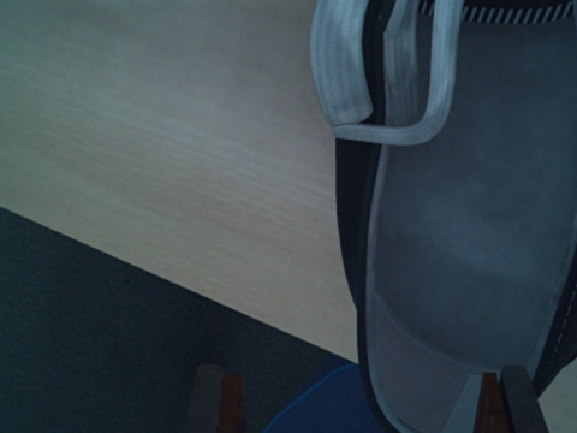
### Say the depth of the spot at pixel (548,238). No need to be exact. Tell me briefly.
I'd estimate 21 centimeters.

### Could you estimate how far the spot at pixel (486,217) is from the camera? No need to be exact. Tell me briefly.
21 centimeters, roughly.

### Give the range difference of the spot at pixel (374,182) relative to the spot at pixel (316,61). No need to be exact. Tell me briefly.
The gap is 3 centimeters.

### How far into the scene is the spot at pixel (542,37), counting from the camera? No need to be exact. Tell me briefly.
About 20 centimeters from the camera.

### I need to know which is nearer the camera, the spot at pixel (422,428) or the spot at pixel (435,389). Tell me briefly.
It looks like the spot at pixel (422,428) is nearer.

### Length of the straight line joining the spot at pixel (486,217) and the spot at pixel (316,61)? No need to be exact. Tell me briefly.
Straight line: 8 centimeters.

